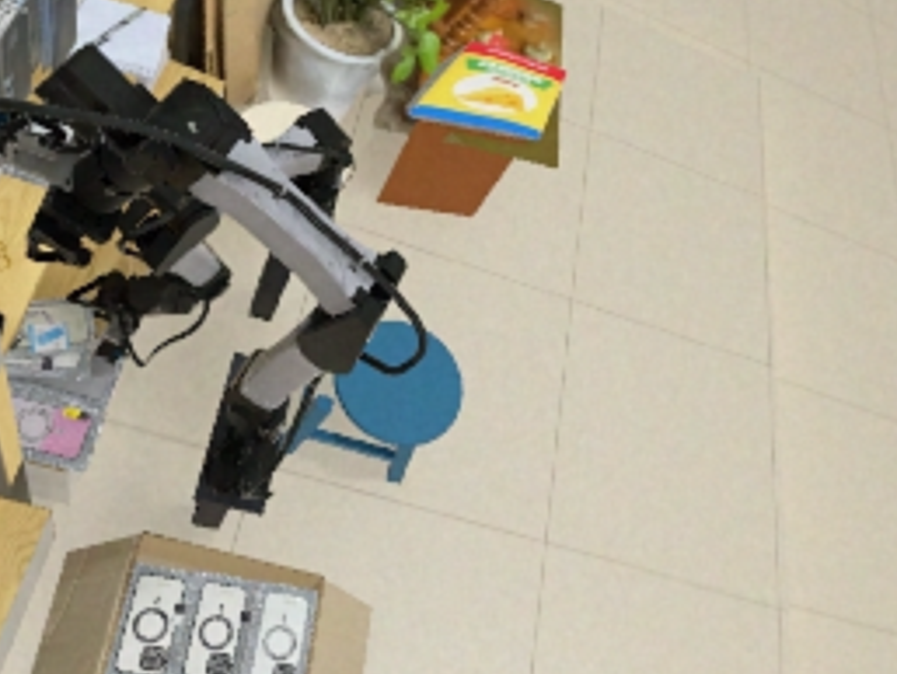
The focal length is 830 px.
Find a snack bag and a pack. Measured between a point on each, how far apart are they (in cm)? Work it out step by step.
Snack bag: pixel (483, 82), depth ≈ 182.4 cm
Pack: pixel (280, 654), depth ≈ 138.0 cm
Difference in the image plane ≈ 114.4 cm
Depth difference = 182.4 - 138.0 = 44.4 cm
Distance = √(difference in the image plane² + depth difference²) = √(114.4² + 44.4²) = 122.7 cm
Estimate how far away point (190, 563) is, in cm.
151.3
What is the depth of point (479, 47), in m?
1.885
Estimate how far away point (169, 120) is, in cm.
68.9
